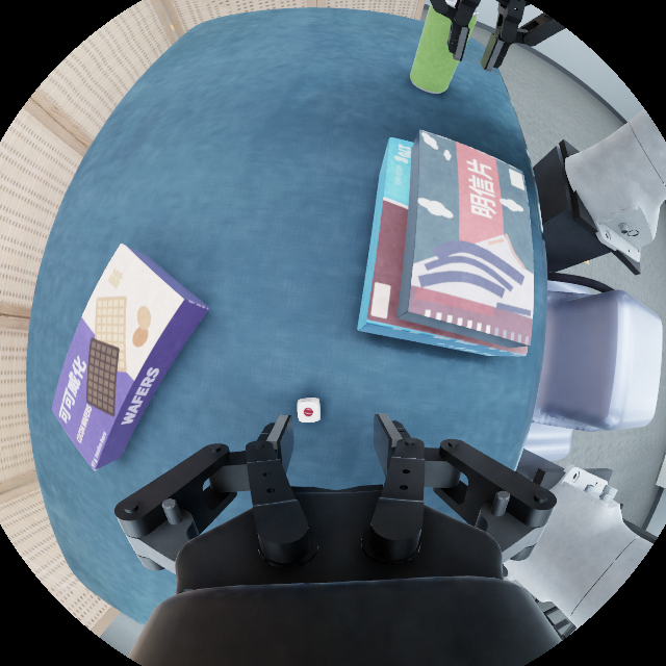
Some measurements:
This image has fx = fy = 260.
[request] From where the camera stands, is the white die @ 306,407 or the postcard box @ 486,231 closer? Answer in a sentence.
[reply] The postcard box is nearer the lens.
[request] From this vantage point, how far off is point 216,156, in centimetres? Answer in a sentence.
[reply] The camera is 23.3 cm from point 216,156.
[request] How much more distant from the viewpoint is point 424,105 than point 122,323, in centimetres? Answer in a sentence.
[reply] It's 6.6 cm deeper.
[request] Say which is nearer to the lens: point 91,443 or point 399,589. Answer in a sentence.
[reply] The closer one is point 399,589.
[request] depth from camera for point 426,235
Answer in centimetres. Answer in a sentence.
[reply] I'd estimate 14.6 cm.
[request] Depth to point 372,358, please. Answer in centimetres. Answer in a sentence.
[reply] That's 22.2 cm.
[request] The white die @ 306,407 and point 399,589: distance, in centimetres? Tell me briefly.
[reply] Roughly 18.8 cm.
